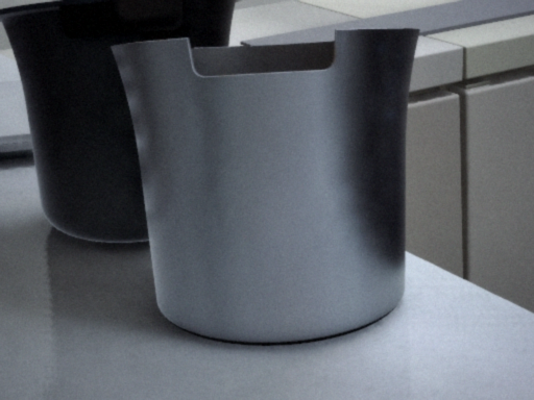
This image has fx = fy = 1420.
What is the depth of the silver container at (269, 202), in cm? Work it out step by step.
True size ≈ 14.4 cm
Edges: (144, 196), (405, 182)
Size in the image = √((405 - 144)² + (196 - 182)²) = 261 px
Depth = focal length · true size / size in the image = 1420 · 14.4 / 261 = 78.3 cm
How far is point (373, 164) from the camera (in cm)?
75.4
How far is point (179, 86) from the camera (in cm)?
72.6
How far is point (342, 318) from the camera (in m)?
0.770
